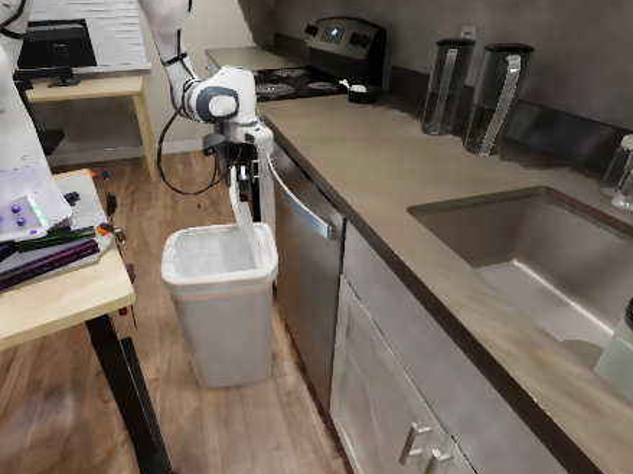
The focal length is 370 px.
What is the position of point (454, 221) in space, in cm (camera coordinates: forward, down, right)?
(89.3, -3.7, 30.9)

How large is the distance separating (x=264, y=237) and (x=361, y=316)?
0.56m

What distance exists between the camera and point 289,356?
158.4 centimetres

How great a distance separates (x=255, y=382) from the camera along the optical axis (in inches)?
57.81

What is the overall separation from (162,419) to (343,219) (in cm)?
103.8

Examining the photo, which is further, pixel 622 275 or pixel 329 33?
pixel 329 33

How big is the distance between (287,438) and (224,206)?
5.753 feet

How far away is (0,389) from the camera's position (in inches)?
53.47

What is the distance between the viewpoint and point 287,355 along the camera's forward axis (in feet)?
5.22

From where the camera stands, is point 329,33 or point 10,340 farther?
point 329,33

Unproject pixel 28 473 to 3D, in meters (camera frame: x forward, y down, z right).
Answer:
(1.128, 0.769, -0.941)

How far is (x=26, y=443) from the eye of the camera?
1203mm

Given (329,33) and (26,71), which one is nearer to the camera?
(26,71)

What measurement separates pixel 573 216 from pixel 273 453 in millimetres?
1104

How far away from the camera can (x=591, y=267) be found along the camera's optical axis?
0.86m

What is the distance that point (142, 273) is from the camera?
6.556ft

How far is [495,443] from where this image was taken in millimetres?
519
